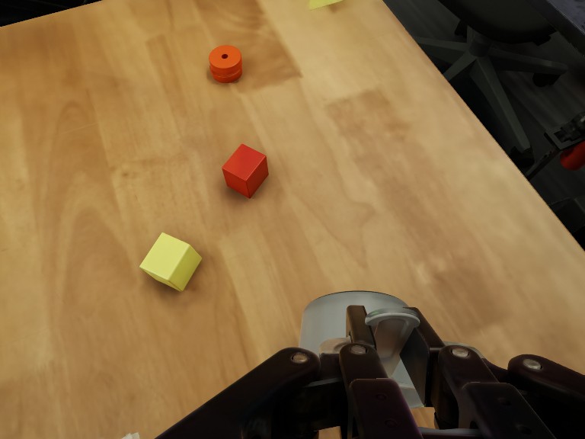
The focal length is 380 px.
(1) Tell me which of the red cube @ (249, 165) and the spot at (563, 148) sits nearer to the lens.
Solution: red cube @ (249, 165)
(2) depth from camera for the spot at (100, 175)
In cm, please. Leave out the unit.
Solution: 38.1
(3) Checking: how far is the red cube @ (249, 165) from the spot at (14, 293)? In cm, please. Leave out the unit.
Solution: 23.2
